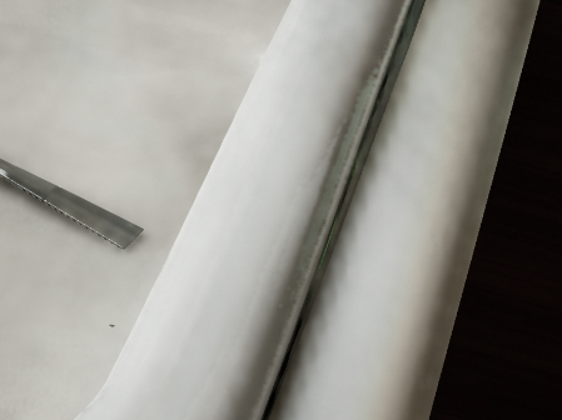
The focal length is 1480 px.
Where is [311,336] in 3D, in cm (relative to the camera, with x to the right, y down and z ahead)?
(0.9, 3.9, 45.3)

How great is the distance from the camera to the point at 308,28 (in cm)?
55.3

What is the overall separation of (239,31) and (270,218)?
1.383ft

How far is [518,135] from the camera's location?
2.127 m

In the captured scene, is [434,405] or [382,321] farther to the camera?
[434,405]

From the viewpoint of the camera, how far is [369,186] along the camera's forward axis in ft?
1.685

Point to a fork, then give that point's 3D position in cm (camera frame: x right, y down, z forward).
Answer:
(88, 216), at (-9.9, 0.4, 75.6)

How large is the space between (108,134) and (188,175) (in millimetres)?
54

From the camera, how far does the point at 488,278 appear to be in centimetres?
187.9

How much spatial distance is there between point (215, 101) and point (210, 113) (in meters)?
0.010

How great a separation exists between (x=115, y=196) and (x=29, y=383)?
141mm

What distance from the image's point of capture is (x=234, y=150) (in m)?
0.496

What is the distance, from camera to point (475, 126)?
562 mm

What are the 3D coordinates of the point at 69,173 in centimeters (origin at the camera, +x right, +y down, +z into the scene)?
(-11.3, -2.0, 78.9)

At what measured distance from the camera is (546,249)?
6.366 ft

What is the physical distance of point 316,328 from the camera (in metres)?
0.456

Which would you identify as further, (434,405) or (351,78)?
(434,405)

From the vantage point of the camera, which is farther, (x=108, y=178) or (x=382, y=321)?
(x=108, y=178)
